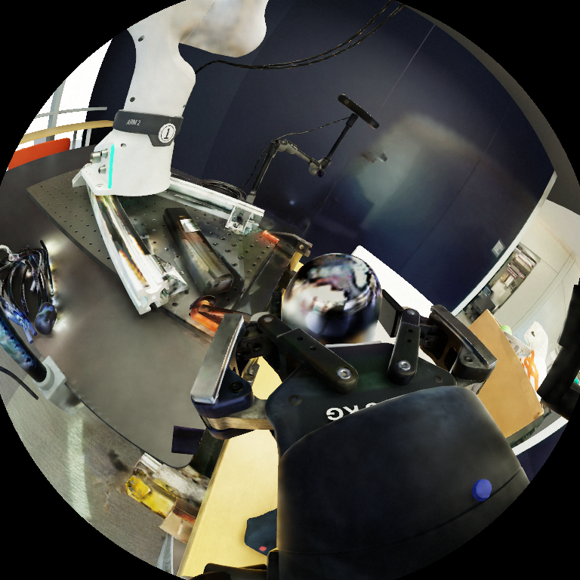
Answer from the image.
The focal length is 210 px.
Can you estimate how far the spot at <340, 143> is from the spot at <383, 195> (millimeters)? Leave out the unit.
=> 579
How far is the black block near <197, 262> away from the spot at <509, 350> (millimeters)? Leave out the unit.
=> 921
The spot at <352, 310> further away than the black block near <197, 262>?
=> no
